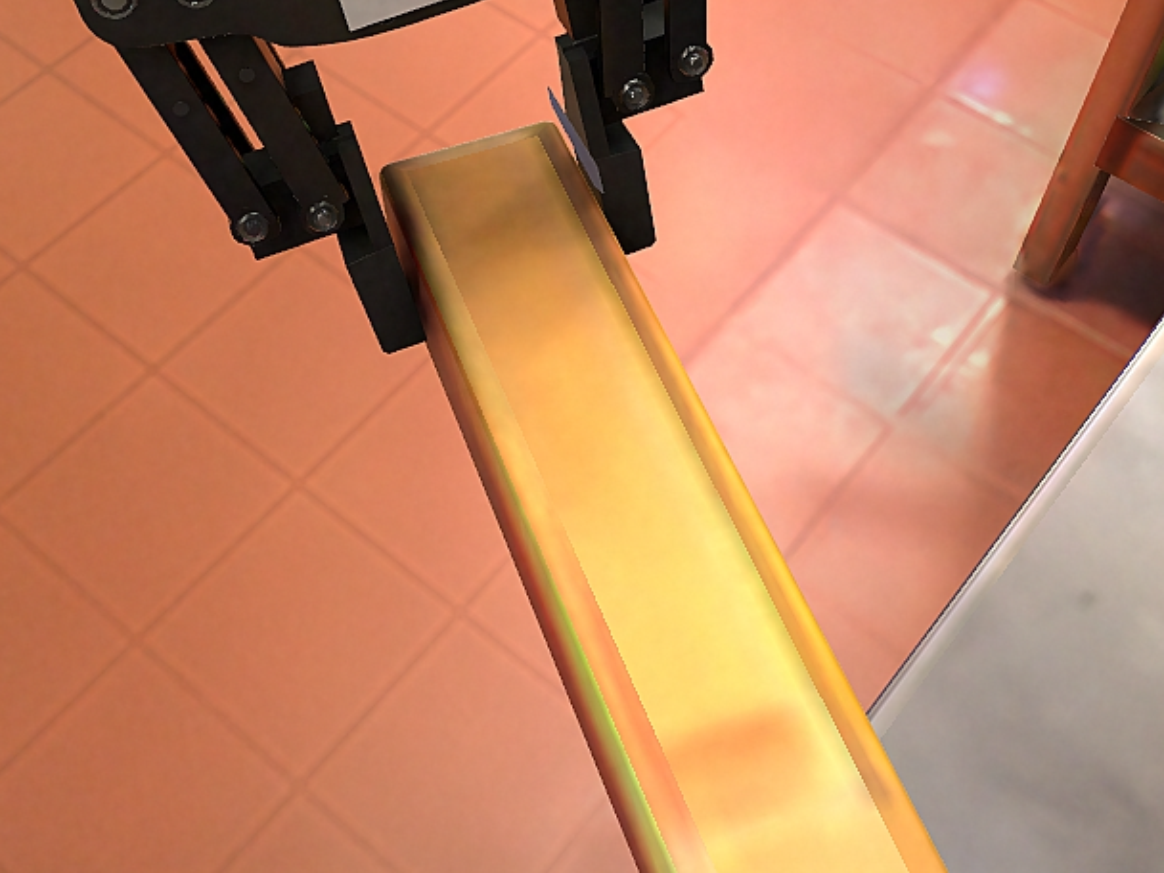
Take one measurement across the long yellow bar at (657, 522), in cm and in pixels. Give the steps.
Real size ≈ 3.3 cm
Endpoints: (526, 591), (742, 478)
Apparent size = √((742 − 526)² + (591 − 478)²) = 244 px
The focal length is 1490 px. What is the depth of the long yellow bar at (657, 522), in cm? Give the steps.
Depth = focal length × real size / apparent size = 1490 × 3.3 / 244 = 20.2 cm
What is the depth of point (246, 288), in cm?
113.1
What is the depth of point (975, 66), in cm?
125.4
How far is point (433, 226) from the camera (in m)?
0.24
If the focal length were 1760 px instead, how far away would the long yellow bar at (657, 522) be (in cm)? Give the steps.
Depth = focal length × real size / apparent size = 1760 × 3.3 / 244 = 23.8 cm
